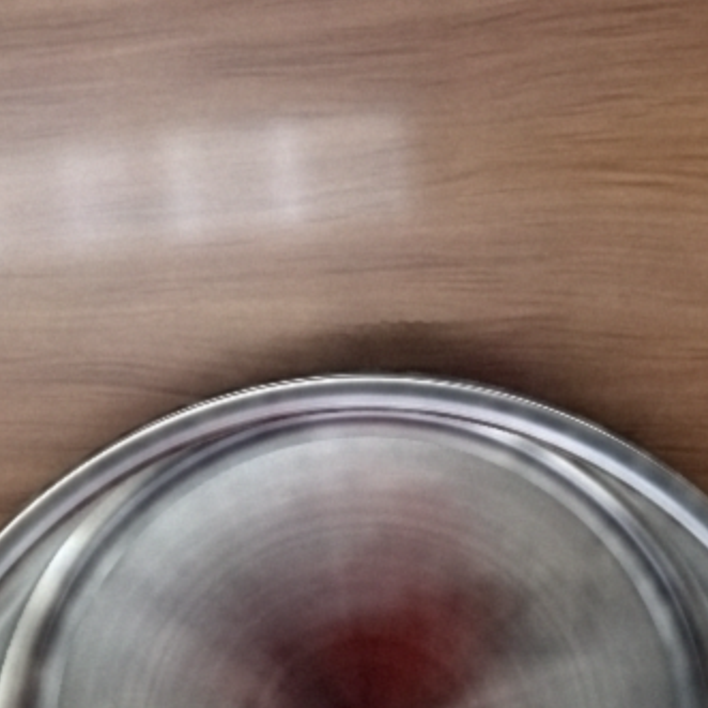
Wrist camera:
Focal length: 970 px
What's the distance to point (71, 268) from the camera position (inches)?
4.4 in.
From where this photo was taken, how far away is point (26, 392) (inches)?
4.5 in.
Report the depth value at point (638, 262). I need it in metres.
0.116 m.
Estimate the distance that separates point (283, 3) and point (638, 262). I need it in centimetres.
5.2 cm.
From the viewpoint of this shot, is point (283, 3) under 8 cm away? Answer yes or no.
No.
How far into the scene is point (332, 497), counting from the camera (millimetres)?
117 mm.
